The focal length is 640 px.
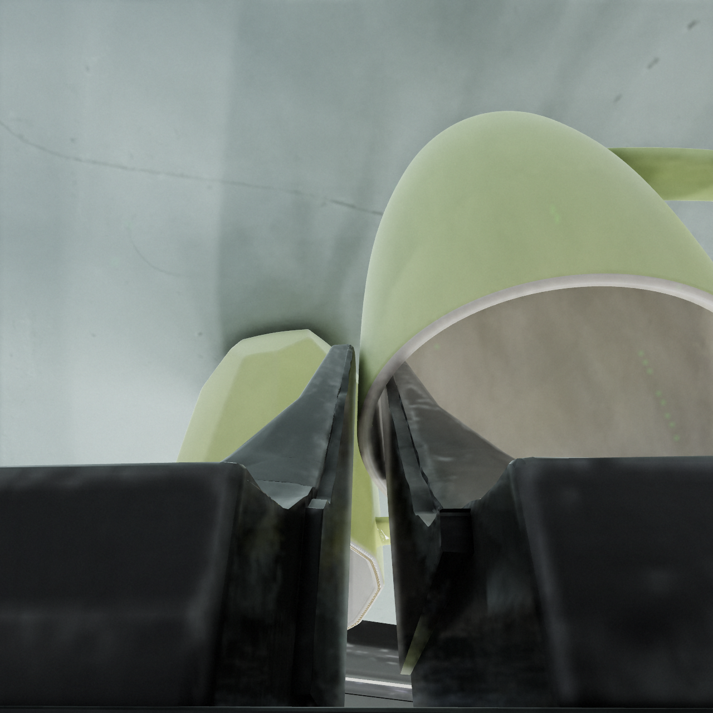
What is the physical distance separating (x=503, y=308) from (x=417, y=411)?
0.381 ft

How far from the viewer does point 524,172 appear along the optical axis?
13.2 cm

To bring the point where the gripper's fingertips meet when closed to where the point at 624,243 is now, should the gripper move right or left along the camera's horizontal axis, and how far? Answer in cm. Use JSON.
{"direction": "right", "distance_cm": 4.3}

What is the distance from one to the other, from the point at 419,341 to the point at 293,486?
0.160 feet

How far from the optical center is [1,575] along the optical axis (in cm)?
3.1

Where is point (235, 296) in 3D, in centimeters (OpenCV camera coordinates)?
(-5.3, -2.7, 28.1)

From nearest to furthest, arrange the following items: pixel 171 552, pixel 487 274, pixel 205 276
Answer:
1. pixel 171 552
2. pixel 487 274
3. pixel 205 276

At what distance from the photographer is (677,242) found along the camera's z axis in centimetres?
11.6

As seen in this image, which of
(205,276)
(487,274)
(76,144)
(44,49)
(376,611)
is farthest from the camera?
(376,611)

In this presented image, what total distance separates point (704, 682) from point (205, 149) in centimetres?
24.1

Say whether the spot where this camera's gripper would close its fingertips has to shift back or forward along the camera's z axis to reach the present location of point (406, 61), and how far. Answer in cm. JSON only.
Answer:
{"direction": "forward", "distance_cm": 7.7}

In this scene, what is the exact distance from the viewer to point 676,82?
22.3cm

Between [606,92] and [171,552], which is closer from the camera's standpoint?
[171,552]

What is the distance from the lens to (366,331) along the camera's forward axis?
0.451 feet

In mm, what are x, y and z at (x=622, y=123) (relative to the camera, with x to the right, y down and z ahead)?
(97, -85, 232)

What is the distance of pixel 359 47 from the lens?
217mm

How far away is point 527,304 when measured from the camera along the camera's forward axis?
0.210 m

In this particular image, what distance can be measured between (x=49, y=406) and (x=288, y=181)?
178 millimetres

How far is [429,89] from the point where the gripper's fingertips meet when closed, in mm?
127

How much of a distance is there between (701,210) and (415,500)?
0.236 m

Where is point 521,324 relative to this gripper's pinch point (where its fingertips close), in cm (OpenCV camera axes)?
(5.0, -0.9, 6.4)

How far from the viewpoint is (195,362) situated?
30.6 cm

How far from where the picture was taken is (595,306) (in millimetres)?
192

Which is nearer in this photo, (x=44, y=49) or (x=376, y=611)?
(x=44, y=49)

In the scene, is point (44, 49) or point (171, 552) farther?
point (44, 49)

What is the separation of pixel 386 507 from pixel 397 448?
29.2cm

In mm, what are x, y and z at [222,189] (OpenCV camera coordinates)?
(-52, -66, 249)
